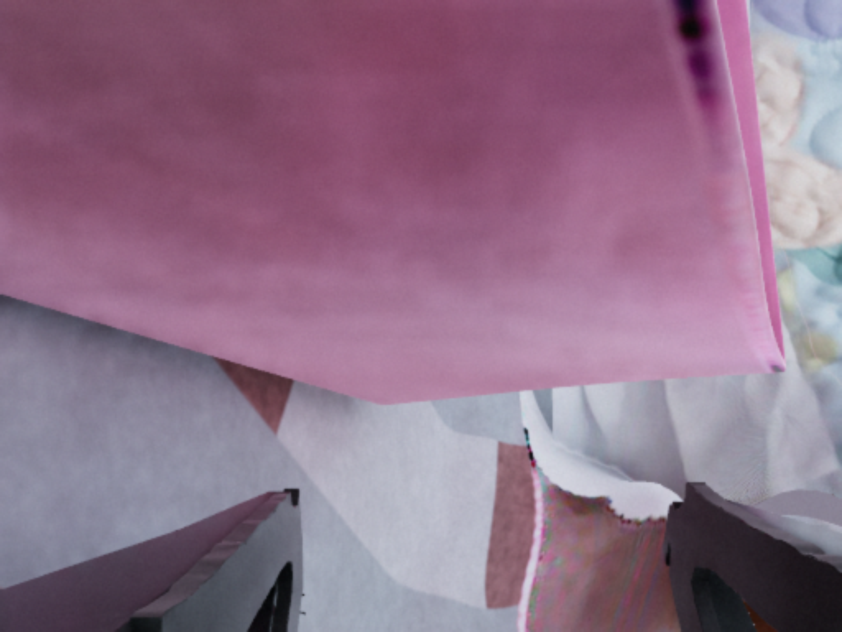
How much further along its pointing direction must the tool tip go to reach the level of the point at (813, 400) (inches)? roughly 6.7 inches
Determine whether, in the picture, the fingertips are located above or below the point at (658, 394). below
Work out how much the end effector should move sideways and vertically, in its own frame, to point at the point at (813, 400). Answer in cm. right 12.8 centimetres, down 6.0 centimetres
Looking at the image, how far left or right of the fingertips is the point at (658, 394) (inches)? right 3.4 inches
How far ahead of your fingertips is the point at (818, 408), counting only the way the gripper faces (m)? roughly 0.166 metres
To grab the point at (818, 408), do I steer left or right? right
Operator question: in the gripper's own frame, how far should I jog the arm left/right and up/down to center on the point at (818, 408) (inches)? right 5.1 inches, down 2.4 inches
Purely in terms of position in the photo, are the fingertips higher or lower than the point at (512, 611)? higher
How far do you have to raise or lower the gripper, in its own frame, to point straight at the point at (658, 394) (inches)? down 3.1 inches
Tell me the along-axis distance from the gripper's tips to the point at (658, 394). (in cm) roughly 21.6 centimetres
